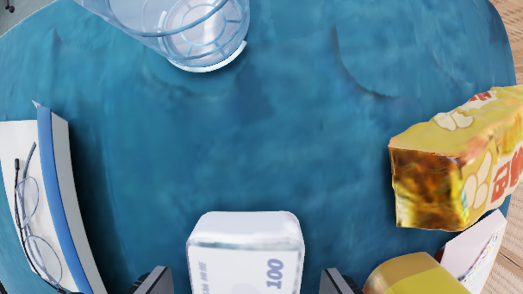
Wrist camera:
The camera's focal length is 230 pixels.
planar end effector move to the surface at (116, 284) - left by 0.10m / down by 0.03m
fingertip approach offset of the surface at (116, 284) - 0.02m
